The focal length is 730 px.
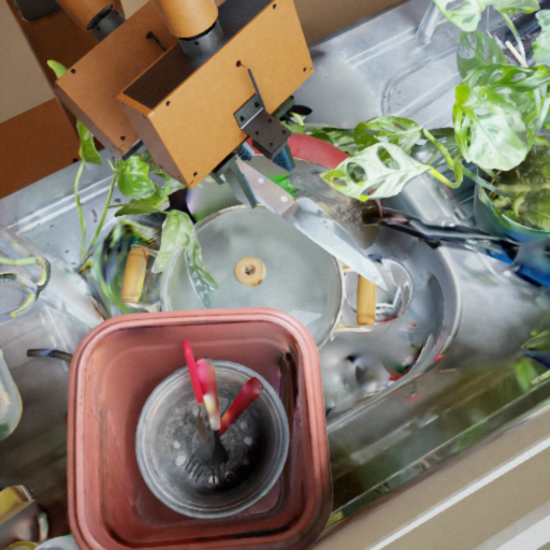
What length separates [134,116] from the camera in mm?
564

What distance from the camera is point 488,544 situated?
20.9 centimetres

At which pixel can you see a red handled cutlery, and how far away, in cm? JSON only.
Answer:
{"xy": [208, 386], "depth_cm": 73.2}

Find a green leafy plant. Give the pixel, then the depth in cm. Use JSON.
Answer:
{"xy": [131, 169], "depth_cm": 80.0}

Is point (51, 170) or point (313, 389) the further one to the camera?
point (51, 170)

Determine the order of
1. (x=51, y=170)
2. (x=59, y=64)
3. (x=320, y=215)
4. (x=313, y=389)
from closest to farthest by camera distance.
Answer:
1. (x=313, y=389)
2. (x=320, y=215)
3. (x=59, y=64)
4. (x=51, y=170)

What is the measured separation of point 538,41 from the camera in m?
0.65

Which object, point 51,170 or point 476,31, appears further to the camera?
point 51,170

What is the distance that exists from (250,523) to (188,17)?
466 mm

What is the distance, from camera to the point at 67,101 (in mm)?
680

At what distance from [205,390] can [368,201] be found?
0.35 meters

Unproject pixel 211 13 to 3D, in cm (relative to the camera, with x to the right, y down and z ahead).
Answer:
(-4.7, -19.4, 53.9)

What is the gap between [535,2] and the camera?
72.4 cm

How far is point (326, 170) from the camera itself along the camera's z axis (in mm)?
930

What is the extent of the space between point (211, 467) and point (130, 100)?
43.2 cm

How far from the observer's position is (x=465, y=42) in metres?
0.77

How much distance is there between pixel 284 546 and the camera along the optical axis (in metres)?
0.61

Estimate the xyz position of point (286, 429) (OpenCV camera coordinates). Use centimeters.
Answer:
(1.1, 15.3, 72.1)

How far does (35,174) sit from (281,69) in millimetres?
1121
